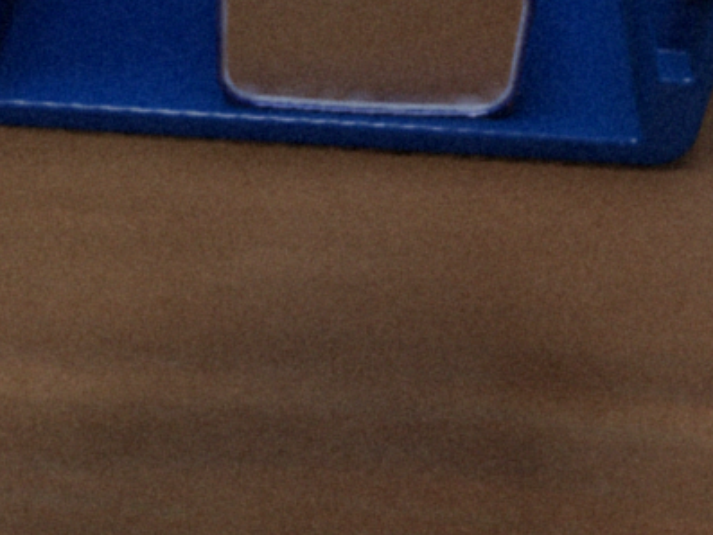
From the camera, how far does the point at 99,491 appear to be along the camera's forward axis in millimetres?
152

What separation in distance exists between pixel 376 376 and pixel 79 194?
0.150 ft

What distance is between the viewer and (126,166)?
0.184m

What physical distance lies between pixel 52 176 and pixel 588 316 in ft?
0.226

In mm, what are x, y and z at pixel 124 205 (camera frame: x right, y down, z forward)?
(-29, -8, 180)

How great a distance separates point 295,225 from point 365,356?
0.86 inches

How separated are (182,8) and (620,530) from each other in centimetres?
9.4

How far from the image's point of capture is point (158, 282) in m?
0.172

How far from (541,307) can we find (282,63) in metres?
0.044

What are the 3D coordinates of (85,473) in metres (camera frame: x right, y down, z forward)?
(-0.029, 0.022, 0.154)

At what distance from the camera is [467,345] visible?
169 mm

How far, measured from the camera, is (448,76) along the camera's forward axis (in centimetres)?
18.3

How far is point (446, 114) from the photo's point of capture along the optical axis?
186 mm

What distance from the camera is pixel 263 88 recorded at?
0.605 ft

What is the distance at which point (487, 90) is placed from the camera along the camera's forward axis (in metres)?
0.185

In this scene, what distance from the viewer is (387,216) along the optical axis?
7.15 inches

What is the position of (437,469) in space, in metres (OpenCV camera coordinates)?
(0.009, 0.022, 0.157)

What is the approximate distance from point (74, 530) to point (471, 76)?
0.076 m
